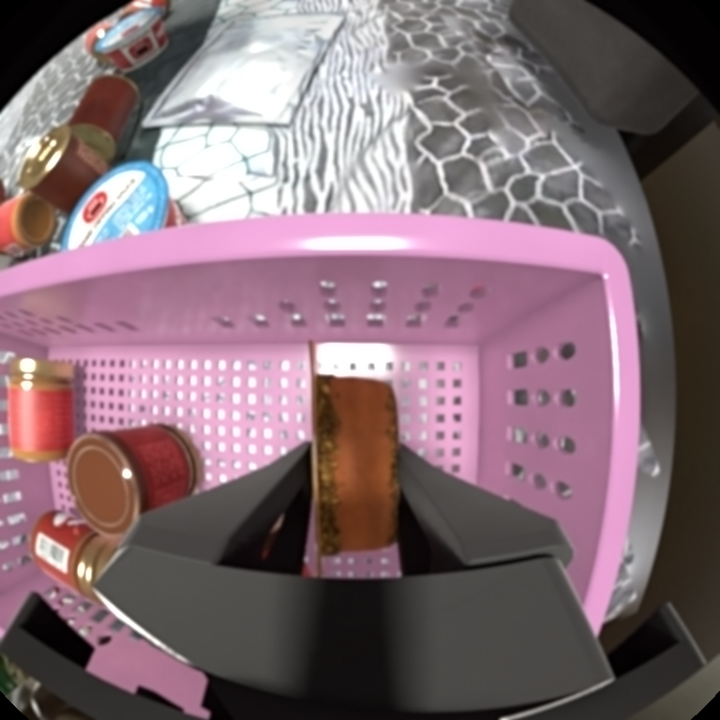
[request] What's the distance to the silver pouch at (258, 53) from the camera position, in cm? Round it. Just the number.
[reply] 18
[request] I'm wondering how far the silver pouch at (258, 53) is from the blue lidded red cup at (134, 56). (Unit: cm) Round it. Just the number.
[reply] 17
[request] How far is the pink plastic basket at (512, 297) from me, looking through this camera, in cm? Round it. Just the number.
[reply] 10
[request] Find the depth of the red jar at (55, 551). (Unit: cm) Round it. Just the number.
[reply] 12
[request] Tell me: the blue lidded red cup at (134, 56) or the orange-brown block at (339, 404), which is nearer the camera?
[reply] orange-brown block
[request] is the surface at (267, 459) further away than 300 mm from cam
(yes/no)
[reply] No
